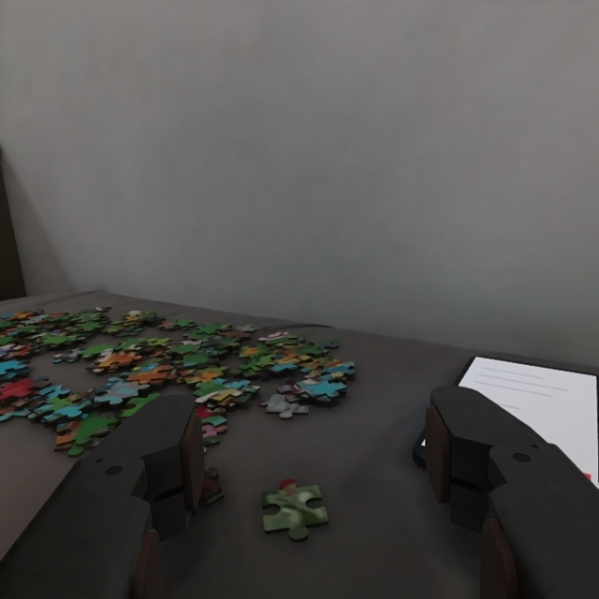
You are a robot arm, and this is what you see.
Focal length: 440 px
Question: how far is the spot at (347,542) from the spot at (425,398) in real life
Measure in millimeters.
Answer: 135

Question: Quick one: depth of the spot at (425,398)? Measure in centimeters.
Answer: 29.2

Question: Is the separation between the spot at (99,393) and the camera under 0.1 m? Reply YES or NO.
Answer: NO

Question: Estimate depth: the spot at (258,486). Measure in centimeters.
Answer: 21.4

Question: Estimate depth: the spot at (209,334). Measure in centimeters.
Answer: 41.9

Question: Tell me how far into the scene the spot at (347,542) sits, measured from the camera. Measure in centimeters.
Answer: 17.8

